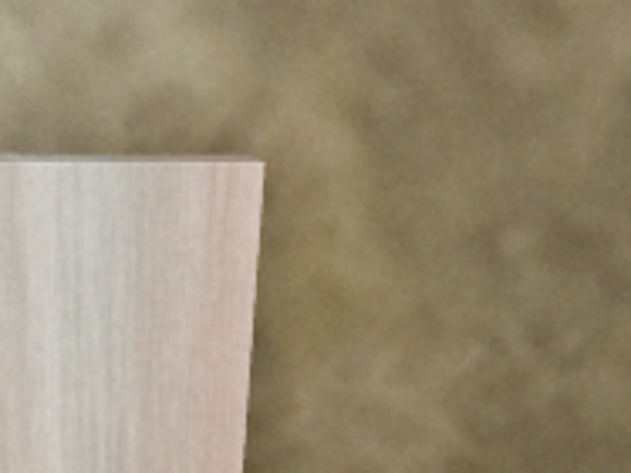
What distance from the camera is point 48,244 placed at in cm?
7.6

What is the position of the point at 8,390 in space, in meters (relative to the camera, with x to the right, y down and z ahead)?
(-0.053, 0.027, 0.079)

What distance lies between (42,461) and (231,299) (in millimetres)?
45

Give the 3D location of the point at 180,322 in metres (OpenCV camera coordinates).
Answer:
(-0.025, 0.015, 0.087)

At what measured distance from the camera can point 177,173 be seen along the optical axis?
81mm

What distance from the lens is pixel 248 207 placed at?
86 mm

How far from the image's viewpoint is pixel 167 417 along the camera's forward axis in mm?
90

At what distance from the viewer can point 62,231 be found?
0.250 ft

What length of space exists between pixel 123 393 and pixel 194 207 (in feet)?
0.11

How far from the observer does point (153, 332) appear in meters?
0.09

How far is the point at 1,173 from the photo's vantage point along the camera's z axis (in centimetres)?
7.1

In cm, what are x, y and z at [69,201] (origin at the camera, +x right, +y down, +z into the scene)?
(-4.0, -0.5, 7.5)

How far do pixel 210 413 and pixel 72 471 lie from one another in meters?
0.03

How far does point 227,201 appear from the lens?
0.278 ft

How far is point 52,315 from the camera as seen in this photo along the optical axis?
0.258 feet
